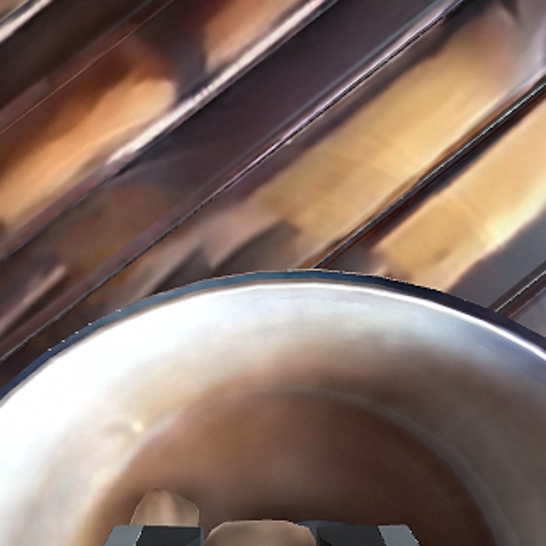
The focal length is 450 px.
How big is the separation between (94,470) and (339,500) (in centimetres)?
7.1

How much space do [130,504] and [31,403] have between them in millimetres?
51

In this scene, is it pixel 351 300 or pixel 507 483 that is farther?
pixel 507 483

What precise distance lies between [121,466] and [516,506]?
11.0 centimetres

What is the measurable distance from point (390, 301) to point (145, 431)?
0.08 m

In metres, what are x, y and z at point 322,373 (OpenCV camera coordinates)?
(0.013, 0.028, 0.134)

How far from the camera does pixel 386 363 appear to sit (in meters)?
0.13

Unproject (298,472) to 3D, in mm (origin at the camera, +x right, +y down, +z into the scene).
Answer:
(7, 57, 139)

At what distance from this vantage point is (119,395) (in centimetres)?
12.5

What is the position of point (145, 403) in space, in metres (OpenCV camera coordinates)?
(-0.037, 0.036, 0.129)

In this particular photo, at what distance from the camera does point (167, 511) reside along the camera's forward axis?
13.0cm

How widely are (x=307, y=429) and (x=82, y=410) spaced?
0.06m

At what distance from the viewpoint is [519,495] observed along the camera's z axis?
13.4 cm

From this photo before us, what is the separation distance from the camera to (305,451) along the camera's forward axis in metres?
0.14

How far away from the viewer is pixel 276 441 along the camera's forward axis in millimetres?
138

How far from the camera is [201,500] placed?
13.8cm

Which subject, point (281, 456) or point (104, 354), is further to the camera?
point (281, 456)

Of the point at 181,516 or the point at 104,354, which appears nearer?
the point at 104,354

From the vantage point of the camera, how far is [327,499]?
14.0 cm

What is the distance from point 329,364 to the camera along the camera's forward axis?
131 mm

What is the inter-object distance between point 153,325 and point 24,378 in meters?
0.03
